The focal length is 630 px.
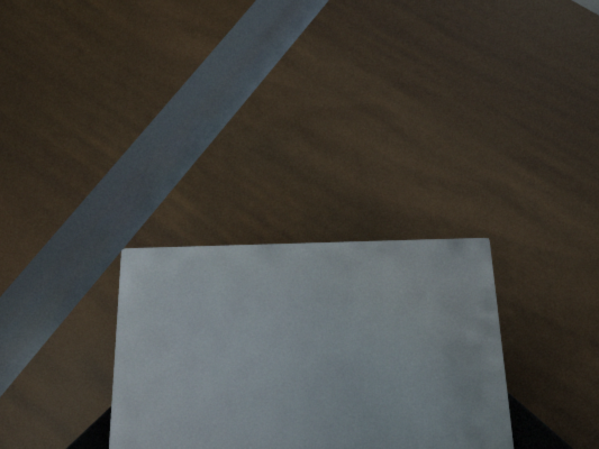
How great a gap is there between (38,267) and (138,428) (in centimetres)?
10.6

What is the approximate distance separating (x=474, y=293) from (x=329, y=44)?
0.403 feet

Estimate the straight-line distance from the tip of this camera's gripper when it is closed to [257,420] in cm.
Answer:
2.8

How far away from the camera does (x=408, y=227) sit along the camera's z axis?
17.5cm

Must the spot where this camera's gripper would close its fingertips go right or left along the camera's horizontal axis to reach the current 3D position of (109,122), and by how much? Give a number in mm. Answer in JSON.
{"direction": "left", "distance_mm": 58}

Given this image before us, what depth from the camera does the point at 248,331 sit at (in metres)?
0.09

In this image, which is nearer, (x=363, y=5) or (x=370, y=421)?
(x=370, y=421)

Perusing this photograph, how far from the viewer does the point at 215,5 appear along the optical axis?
0.645 ft

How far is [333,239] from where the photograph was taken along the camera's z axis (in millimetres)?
175

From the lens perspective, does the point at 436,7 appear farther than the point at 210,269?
Yes

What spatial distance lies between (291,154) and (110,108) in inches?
2.19

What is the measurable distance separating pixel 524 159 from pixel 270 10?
8.8 centimetres

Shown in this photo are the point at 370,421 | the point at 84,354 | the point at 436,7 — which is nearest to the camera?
the point at 370,421

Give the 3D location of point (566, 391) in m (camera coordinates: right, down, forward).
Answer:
(0.069, 0.043, 0.162)

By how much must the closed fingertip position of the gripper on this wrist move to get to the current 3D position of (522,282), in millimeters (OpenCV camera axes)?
(58, -16, 60)

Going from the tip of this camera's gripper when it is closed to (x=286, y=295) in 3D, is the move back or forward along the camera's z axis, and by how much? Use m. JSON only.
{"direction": "back", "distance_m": 0.022}

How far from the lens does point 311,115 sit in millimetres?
185

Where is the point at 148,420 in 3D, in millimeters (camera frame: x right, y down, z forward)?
(-20, 26, 84)

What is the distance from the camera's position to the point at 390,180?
0.587ft

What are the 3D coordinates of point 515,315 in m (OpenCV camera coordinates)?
(0.057, 0.024, 0.167)

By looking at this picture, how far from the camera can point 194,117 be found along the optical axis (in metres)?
0.19

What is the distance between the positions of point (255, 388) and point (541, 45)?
0.495 ft

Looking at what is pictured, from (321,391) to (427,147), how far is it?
0.11 metres

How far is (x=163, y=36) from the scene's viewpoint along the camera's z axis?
0.637 ft

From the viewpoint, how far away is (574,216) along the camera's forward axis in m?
0.17

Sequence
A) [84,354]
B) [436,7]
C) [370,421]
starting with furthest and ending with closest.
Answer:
[436,7] > [84,354] > [370,421]

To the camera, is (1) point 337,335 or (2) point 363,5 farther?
(2) point 363,5
